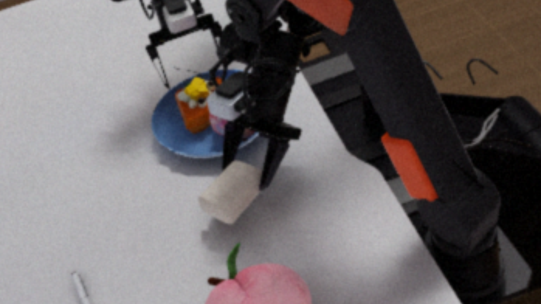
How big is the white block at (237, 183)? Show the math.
Physical span ≈ 8.7 cm
Opposite edges: (211, 215), (253, 166)
Apparent span = sqrt((253 - 211)^2 + (215 - 166)^2) = 65 px
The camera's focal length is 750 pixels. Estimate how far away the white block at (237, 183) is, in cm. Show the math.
Distance from the camera = focal length * physical span / apparent span = 750 * 8.7 / 65 = 100.4 cm
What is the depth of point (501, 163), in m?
1.275
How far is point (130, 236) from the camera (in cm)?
105.2
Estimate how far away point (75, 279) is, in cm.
100.3
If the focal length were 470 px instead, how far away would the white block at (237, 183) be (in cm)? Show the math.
Distance from the camera = focal length * physical span / apparent span = 470 * 8.7 / 65 = 62.9 cm
